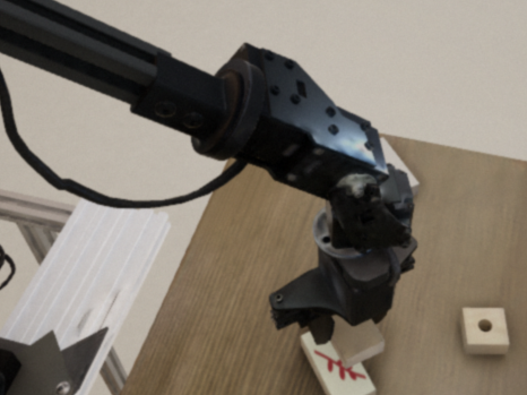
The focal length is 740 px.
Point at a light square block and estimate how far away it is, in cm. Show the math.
Location: (497, 333)
Edge pixels: (461, 331), (507, 331)
Size in pixels = 507 − 461 = 46 px
Real size ≈ 3.2 cm
Depth = focal length × real size ÷ size in pixels = 740 × 3.2 ÷ 46 = 51.5 cm
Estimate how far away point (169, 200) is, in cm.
35.2
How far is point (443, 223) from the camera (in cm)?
60.9
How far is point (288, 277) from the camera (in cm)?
57.8
